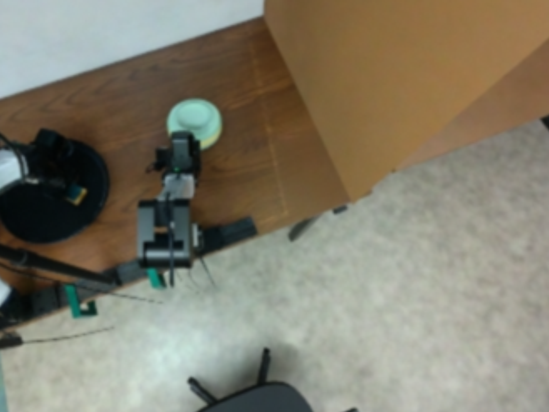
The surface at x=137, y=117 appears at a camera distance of 41.6 inches.
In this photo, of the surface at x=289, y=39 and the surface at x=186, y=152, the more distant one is the surface at x=289, y=39.
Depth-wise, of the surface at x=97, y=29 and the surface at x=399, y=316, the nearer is the surface at x=97, y=29.
